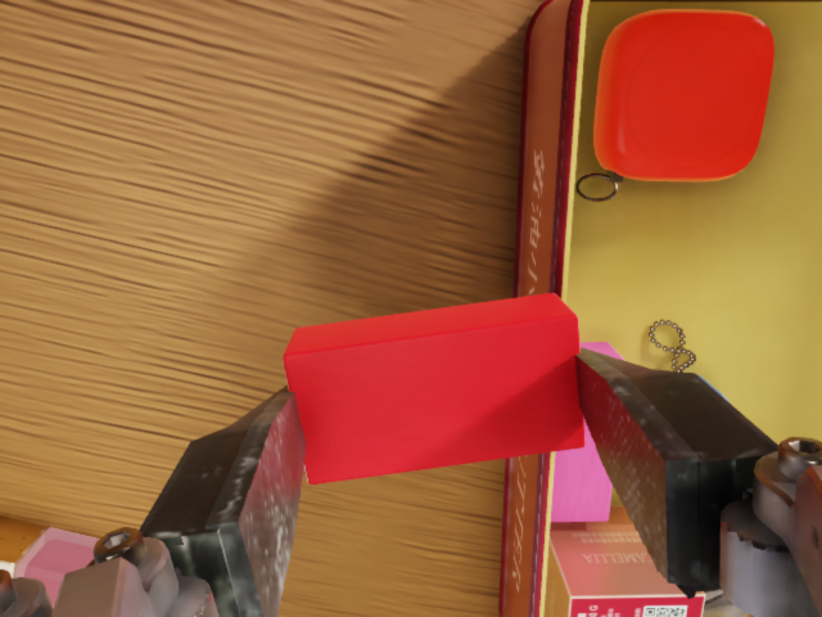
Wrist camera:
How long is the red block at (486, 387) physically? (Unit: centimeters) Roughly is fine. Just the number.
=> 6
Tell me if the red block at (486, 387) would slide into a 2 centimeters opening without touching the sides.
=> no
Measure the width of the red rounded square case at (656, 115) from the image. (Unit: centimeters) Roughly is fine. Just the number.
=> 5
